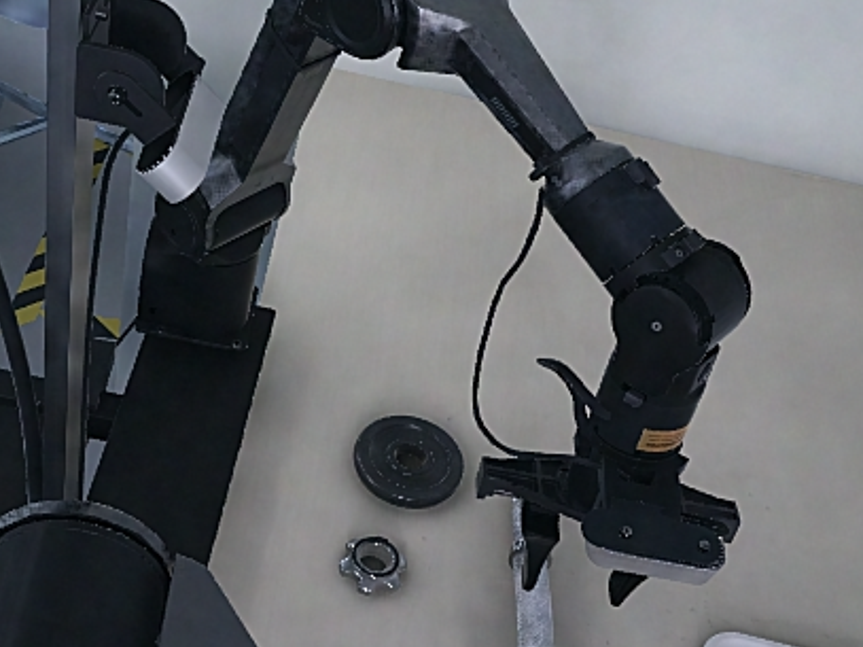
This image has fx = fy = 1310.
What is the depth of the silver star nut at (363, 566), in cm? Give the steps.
Real span ≈ 5.3 cm
Opposite edges: (339, 566), (406, 566)
Apparent span = 406 - 339 = 67 px
Depth = focal length × real span / apparent span = 1310 × 5.3 / 67 = 103.6 cm
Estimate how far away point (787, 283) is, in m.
1.337
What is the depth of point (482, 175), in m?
1.390
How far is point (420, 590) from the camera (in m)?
1.007
